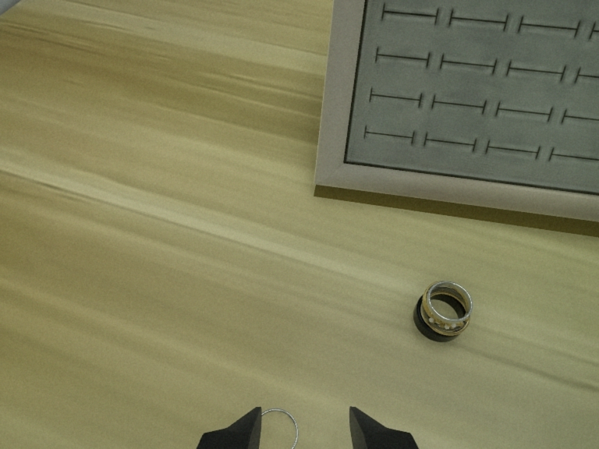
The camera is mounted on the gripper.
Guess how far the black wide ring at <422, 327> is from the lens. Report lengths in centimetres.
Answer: approximately 20.0 centimetres
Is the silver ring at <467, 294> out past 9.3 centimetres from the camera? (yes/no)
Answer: yes
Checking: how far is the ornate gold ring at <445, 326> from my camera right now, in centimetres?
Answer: approximately 19.1 centimetres
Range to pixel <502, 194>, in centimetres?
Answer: approximately 22.7 centimetres
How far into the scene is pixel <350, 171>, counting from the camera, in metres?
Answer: approximately 0.235 metres
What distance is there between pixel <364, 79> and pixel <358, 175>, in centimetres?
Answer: approximately 4.8 centimetres
